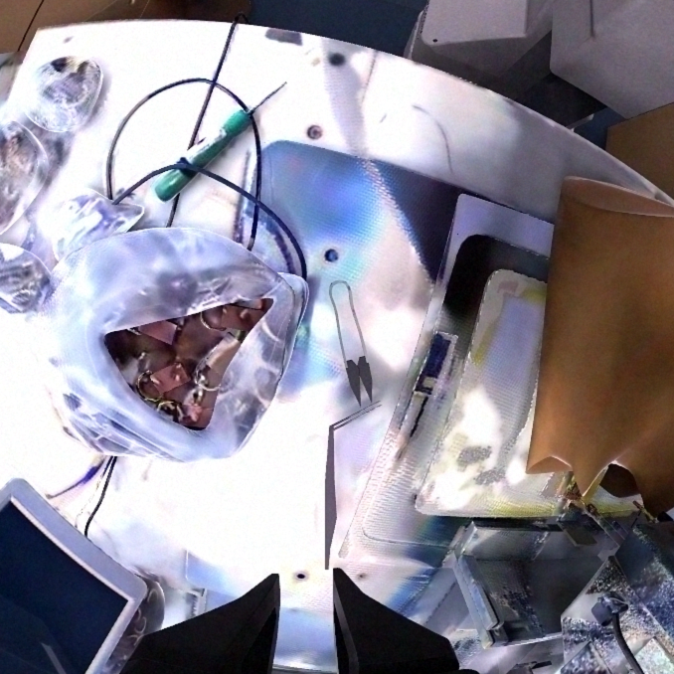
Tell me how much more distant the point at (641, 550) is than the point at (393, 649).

4.8 inches

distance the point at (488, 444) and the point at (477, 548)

4.5 inches

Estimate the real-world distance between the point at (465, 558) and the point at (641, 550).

6.6 inches

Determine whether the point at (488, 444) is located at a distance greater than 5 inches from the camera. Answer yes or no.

Yes

